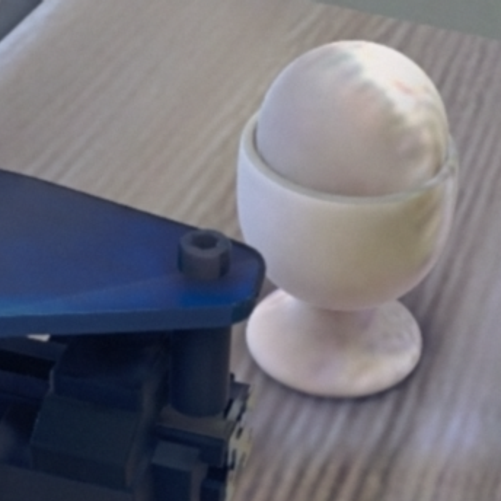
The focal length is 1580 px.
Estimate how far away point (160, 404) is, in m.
0.168
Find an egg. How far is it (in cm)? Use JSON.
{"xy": [379, 139], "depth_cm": 32.7}
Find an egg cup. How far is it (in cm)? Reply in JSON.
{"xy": [348, 337], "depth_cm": 36.7}
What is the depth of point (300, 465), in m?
0.349
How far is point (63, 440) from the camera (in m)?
0.160
